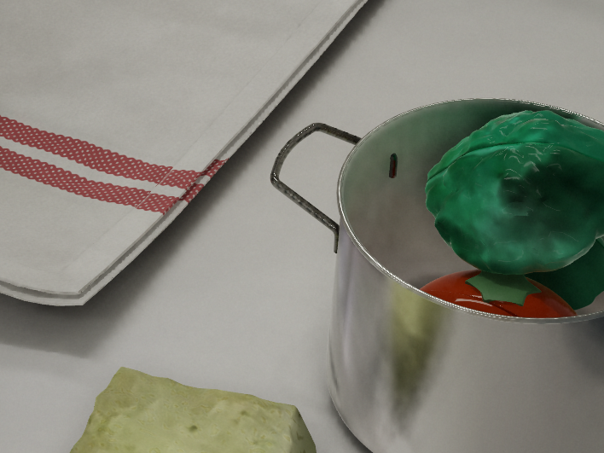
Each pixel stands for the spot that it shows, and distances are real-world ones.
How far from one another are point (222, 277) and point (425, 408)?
0.103 meters

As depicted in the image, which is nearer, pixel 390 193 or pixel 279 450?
pixel 279 450

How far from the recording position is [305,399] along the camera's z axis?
1.939 feet

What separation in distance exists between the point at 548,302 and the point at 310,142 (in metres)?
0.143

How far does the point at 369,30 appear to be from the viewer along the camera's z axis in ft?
2.410

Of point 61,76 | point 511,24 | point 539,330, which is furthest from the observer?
point 511,24

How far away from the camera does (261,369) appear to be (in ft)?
1.966

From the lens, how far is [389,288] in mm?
535

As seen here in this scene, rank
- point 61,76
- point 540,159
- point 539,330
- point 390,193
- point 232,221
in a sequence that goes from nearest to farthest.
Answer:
point 539,330
point 540,159
point 390,193
point 232,221
point 61,76

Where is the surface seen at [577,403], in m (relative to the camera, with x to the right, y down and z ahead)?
(0.071, 0.045, 0.545)

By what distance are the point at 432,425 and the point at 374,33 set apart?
0.218 meters

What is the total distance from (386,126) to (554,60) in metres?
0.163

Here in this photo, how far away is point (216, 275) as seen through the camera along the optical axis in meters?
0.630

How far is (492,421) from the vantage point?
1.786 feet

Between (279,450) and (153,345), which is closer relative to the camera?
(279,450)

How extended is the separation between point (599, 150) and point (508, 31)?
18.2 centimetres

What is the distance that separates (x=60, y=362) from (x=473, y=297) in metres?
0.120

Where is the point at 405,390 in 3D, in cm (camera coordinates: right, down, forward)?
(2.7, 4.3, 54.9)

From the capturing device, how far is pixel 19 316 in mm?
610

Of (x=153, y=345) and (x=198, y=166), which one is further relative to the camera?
(x=198, y=166)

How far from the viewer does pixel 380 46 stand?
72.7cm

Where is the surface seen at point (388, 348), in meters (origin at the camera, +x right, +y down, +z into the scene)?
(0.022, 0.032, 0.546)

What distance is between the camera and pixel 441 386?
0.542 meters
